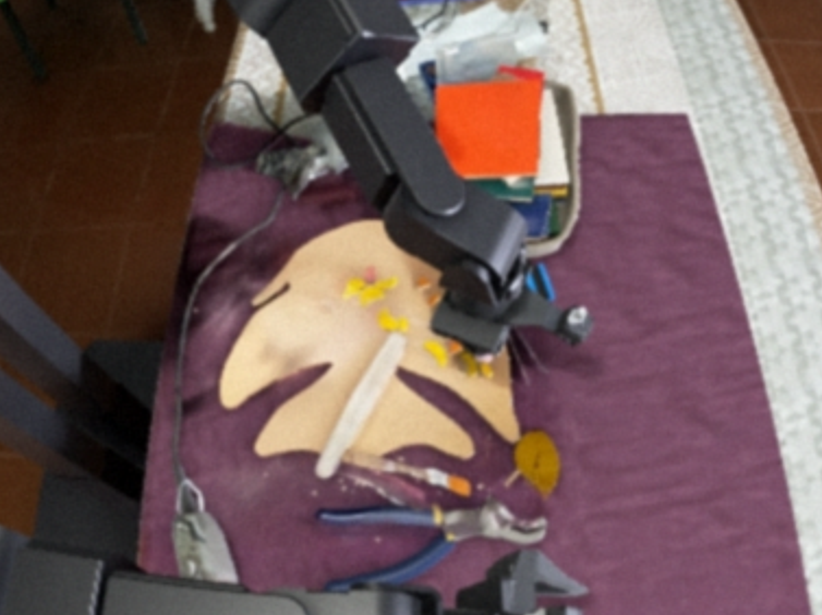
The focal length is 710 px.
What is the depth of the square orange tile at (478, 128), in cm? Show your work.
True span ≈ 12.5 cm
Opposite edges: (436, 128), (538, 128)
Span in the image = 538 − 436 = 102 px
Distance from the camera = focal length × true span ÷ span in the image = 710 × 12.5 ÷ 102 = 87.0 cm
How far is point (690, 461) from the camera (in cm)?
69.6
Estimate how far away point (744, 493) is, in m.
0.675
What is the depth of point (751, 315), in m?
0.795
